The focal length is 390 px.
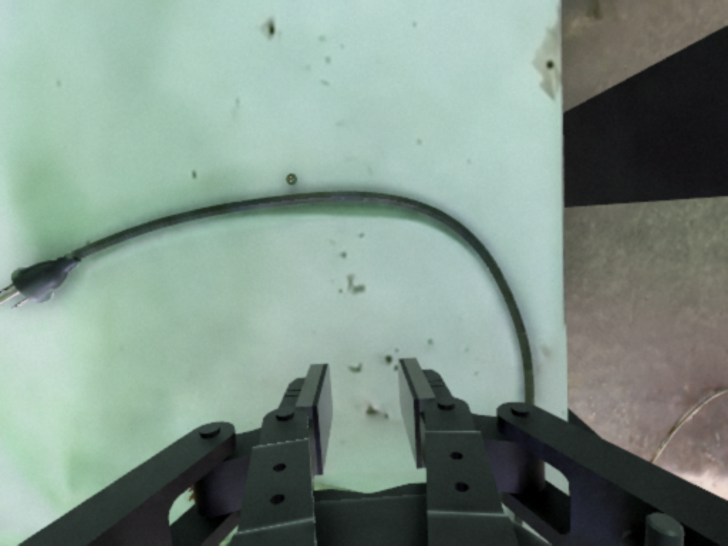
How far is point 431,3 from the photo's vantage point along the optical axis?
25.8cm

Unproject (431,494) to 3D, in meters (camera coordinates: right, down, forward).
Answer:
(0.012, 0.038, 0.067)

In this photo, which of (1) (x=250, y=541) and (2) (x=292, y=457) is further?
(2) (x=292, y=457)

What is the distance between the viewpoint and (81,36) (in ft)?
0.846

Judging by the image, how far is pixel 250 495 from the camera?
7.0 cm

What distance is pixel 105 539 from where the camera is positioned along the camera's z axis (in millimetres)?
70

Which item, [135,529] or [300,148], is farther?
[300,148]

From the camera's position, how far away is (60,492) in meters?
0.299

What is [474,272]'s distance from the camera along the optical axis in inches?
11.06

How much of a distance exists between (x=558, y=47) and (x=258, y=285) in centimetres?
25.9

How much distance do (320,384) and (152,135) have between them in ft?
0.748

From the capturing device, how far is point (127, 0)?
0.838 ft

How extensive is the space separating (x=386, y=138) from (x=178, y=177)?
0.474ft

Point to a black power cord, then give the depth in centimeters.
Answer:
(23,277), 25.7 centimeters

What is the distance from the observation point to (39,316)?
11.08 inches

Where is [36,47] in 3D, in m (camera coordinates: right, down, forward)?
(-0.215, -0.148, 0.259)

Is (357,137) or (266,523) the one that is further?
(357,137)

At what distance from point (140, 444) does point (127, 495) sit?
0.854 feet
